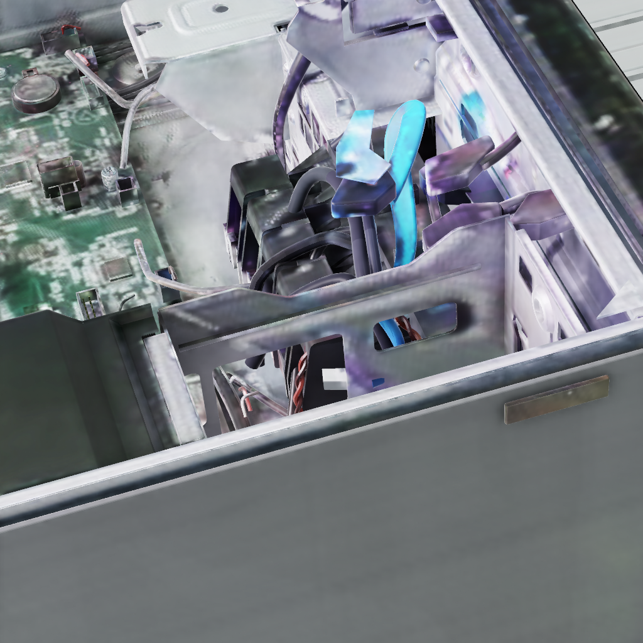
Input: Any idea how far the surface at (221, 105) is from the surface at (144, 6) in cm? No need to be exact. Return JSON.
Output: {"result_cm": 5}
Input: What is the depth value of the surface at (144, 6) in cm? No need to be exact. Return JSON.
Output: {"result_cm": 76}
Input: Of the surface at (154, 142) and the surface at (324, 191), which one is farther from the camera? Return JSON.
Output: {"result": "surface at (154, 142)"}
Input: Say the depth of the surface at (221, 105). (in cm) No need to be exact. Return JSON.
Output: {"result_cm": 76}
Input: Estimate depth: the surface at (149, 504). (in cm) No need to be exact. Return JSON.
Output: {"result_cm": 50}
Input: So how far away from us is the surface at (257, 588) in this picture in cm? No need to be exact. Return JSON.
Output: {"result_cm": 55}
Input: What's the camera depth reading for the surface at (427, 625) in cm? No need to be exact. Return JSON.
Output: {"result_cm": 59}
